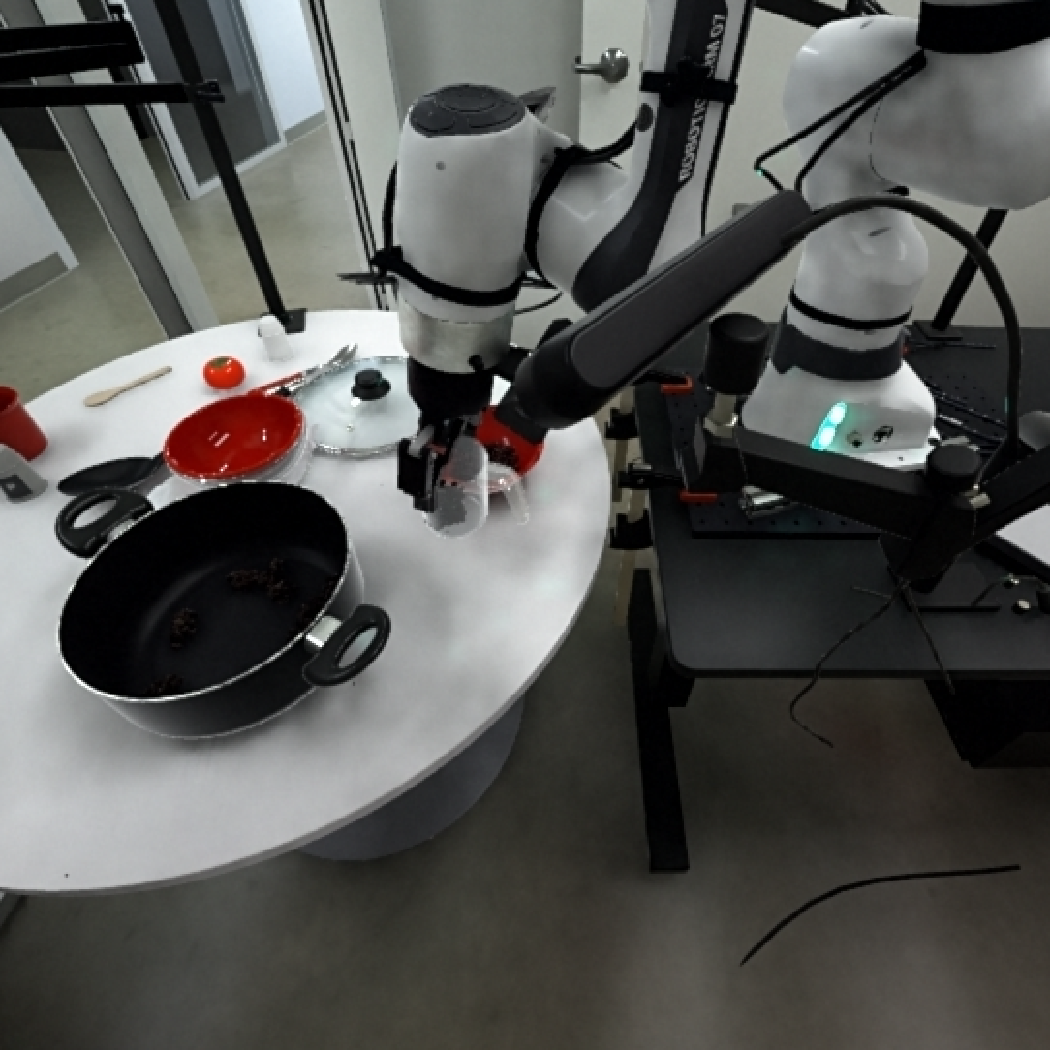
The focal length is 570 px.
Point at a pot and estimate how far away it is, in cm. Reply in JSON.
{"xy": [239, 661], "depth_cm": 58.4}
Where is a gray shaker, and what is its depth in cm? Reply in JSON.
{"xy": [8, 475], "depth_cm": 71.1}
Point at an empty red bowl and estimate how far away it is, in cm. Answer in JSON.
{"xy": [260, 434], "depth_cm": 80.8}
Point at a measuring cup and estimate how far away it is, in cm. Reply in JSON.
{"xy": [454, 514], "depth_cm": 57.2}
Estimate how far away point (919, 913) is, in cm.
101.6
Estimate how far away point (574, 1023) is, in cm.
90.0
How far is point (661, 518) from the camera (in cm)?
63.4
